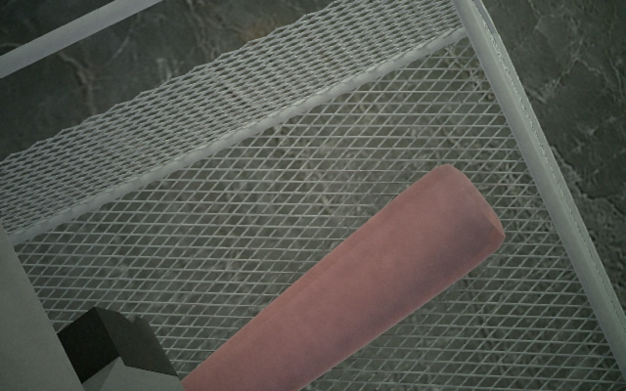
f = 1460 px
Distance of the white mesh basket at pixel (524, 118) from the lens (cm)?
27.3 centimetres

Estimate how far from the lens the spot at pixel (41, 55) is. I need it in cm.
30.4 centimetres

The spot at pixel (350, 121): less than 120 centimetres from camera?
Yes

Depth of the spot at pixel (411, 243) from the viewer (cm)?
34.8 centimetres

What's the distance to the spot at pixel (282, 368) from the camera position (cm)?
35.7 centimetres

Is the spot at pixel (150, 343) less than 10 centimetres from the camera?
No

